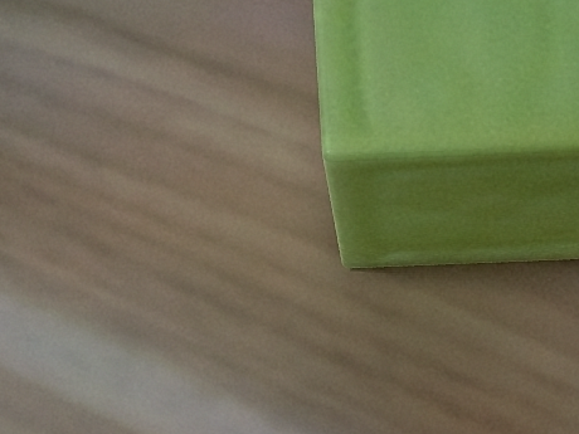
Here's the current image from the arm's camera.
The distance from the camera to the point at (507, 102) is 16.1 cm.
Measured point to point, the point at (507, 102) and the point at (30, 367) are 10.5 cm apart.
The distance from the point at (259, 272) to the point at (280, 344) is 1.5 cm.
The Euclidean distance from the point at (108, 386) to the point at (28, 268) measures 2.9 cm.
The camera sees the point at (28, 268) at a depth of 21.8 cm.
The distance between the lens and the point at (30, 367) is 21.1 cm.
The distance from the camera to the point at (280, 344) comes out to 20.8 cm.
